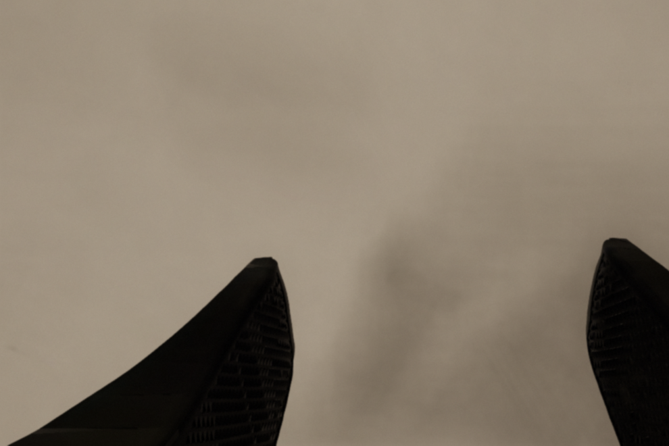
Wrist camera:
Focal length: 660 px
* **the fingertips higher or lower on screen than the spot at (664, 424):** Higher.
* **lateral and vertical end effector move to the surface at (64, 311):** Left 4 inches, then down 2 inches.
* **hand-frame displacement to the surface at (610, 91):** Right 2 inches, then up 1 inch, then forward 3 inches.
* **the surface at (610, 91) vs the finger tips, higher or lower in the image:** Higher.
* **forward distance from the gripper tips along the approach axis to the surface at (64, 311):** 2 inches.
